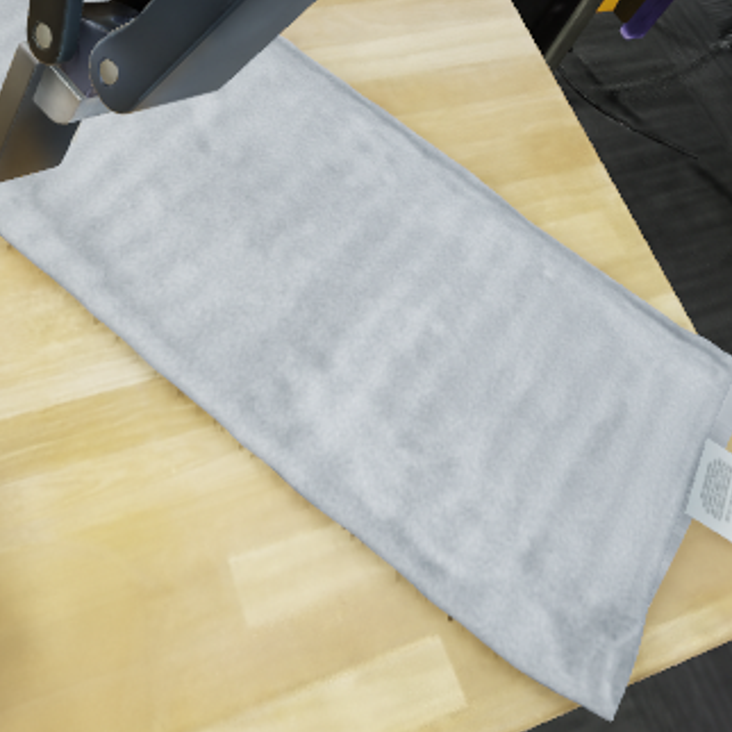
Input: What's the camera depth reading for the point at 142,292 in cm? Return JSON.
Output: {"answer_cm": 40.1}
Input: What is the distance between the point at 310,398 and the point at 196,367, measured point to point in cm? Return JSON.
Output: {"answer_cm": 5.3}
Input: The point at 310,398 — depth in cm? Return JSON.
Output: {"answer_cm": 41.1}
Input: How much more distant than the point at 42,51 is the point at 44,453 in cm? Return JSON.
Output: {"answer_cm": 22.0}
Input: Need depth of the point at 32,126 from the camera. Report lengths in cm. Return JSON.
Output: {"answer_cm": 17.7}
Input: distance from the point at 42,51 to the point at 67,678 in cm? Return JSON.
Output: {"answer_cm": 27.3}
